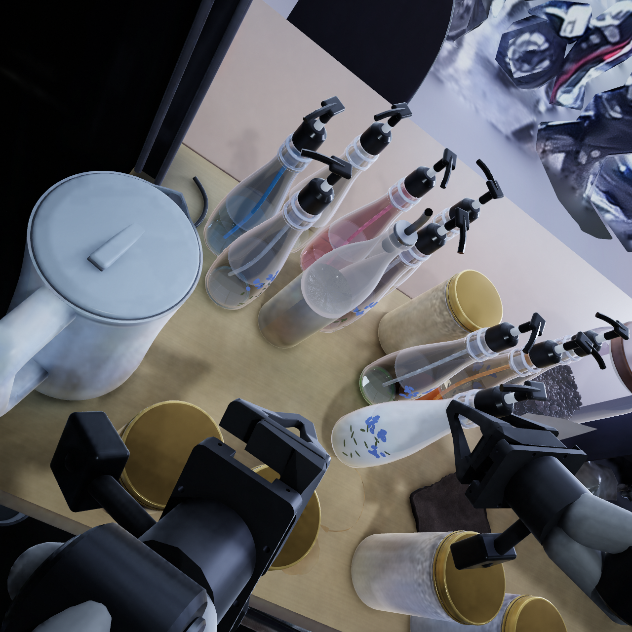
The white jar located at <390, 585> sits 60.6 cm from the camera.
The difference in camera distance, the clear pump bottle located at <398, 379> minus the white kettle located at <99, 288>, is 31.3 cm.
Going straight from the white pump bottle located at <363, 439> to the white jar located at <390, 585> covers 16.5 cm.
The range from the camera to the white pump bottle located at <363, 439> is 62.2 cm.
